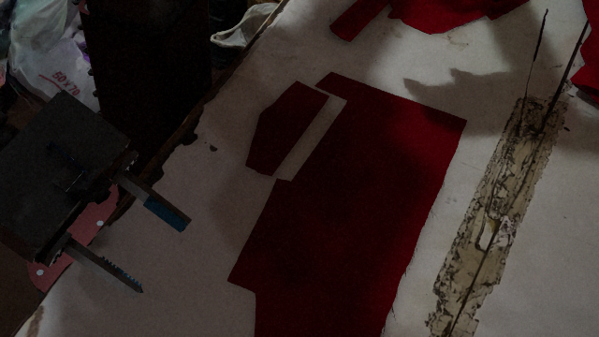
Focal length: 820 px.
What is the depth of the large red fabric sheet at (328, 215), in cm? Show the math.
True size ≈ 18.7 cm
Opposite edges: (270, 192), (414, 249)
Size in pixels = √((414 − 270)² + (249 − 192)²) = 155 px
Depth = focal length × true size ÷ size in pixels = 820 × 18.7 ÷ 155 = 98.9 cm
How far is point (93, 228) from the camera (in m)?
1.534
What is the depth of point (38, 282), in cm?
146.1
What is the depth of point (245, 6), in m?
2.133
